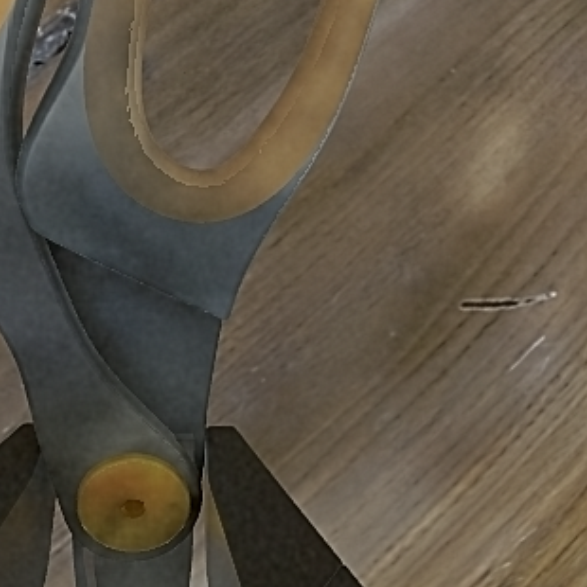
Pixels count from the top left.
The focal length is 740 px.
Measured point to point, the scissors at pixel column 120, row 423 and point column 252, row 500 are 2.0 centimeters apart.
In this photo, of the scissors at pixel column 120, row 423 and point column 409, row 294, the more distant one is point column 409, row 294.
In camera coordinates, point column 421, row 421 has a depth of 25.5 centimeters.
